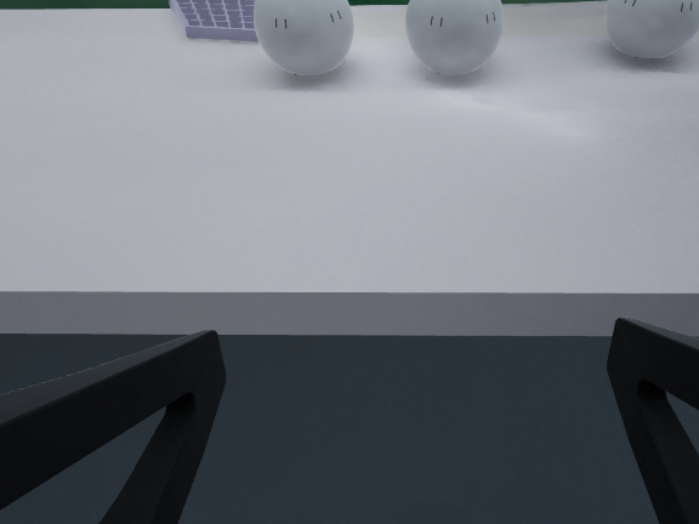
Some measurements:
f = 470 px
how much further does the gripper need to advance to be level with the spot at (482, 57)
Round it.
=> 24 centimeters forward.
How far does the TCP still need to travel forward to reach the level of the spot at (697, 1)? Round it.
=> The spot at (697, 1): 25 centimeters.
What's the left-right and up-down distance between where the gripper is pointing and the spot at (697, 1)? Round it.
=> Jog 18 centimeters right and 9 centimeters up.
